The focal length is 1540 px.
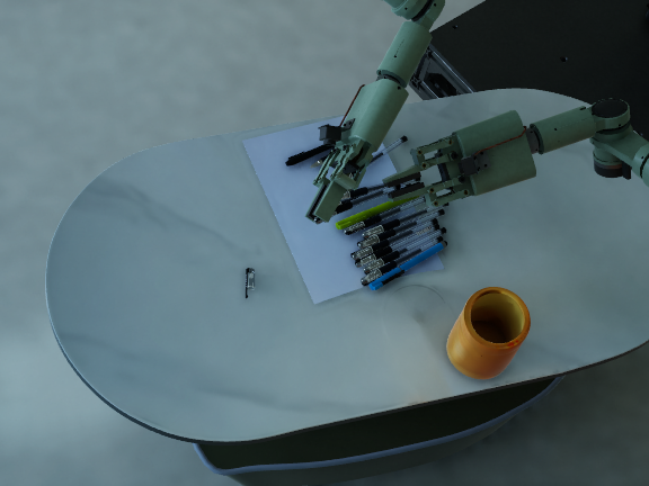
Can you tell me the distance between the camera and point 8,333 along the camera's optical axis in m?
2.626

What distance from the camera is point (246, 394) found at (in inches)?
83.44

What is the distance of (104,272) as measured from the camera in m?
2.181

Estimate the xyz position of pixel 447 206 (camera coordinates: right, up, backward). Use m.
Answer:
(0.187, 0.055, -2.332)

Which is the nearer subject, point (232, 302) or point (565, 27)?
point (232, 302)

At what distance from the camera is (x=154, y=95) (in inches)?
115.25

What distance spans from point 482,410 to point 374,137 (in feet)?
2.123

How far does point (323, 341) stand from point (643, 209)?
0.570 metres

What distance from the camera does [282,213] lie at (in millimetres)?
2276

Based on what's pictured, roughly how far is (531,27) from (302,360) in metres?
0.835

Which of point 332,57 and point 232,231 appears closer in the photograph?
point 232,231

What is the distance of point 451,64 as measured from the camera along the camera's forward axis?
8.515ft

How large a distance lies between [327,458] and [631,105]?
0.794 meters

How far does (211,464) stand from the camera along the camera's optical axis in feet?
7.859

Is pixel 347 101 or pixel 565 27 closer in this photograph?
pixel 565 27

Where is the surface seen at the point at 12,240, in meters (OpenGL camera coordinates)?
(-0.551, 0.005, -2.720)

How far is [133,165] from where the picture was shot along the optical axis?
2280mm

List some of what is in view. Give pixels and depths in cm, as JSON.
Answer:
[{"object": "wooden pen holder", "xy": [482, 315], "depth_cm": 220.0}, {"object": "clear pen", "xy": [414, 236], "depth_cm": 228.0}]
